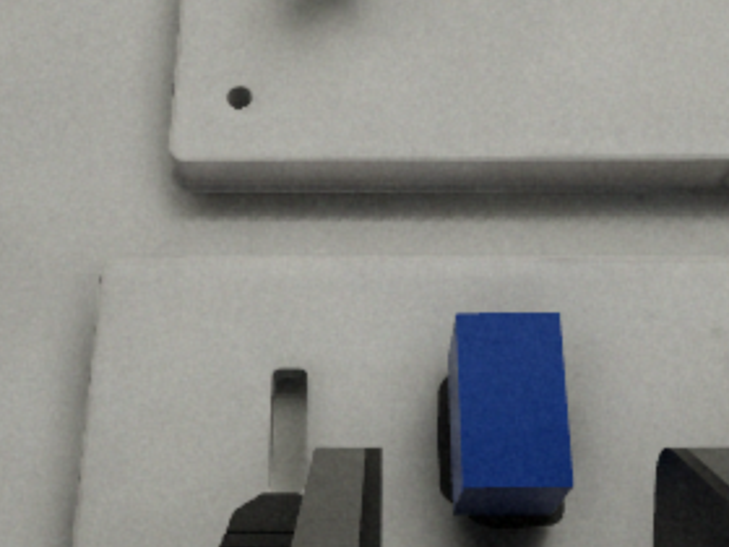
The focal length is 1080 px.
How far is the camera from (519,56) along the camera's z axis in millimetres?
163

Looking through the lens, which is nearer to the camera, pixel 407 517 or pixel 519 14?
pixel 407 517

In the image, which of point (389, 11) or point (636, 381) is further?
point (389, 11)

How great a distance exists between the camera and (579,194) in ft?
0.53

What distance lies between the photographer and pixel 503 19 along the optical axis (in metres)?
0.17

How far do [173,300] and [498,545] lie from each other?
0.05 m

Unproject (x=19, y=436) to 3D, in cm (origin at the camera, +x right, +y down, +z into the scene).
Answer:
(-4.7, 2.2, 14.9)

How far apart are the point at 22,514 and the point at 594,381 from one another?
7.8cm

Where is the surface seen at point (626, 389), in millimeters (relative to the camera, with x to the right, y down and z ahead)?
(34, 15, 142)

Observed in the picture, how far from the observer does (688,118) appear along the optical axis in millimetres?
159

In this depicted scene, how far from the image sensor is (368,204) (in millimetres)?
162

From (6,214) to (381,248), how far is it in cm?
5.6

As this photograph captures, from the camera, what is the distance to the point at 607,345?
145 millimetres

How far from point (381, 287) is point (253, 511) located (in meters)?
0.05

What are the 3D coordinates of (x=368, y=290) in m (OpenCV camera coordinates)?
(0.001, 0.002, 0.148)

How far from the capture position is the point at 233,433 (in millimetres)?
140

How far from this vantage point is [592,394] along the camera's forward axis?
0.14 metres

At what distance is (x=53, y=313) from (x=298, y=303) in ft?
0.12

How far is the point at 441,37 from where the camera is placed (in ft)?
0.54

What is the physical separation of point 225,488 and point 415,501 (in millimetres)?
24

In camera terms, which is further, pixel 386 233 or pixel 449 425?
pixel 386 233
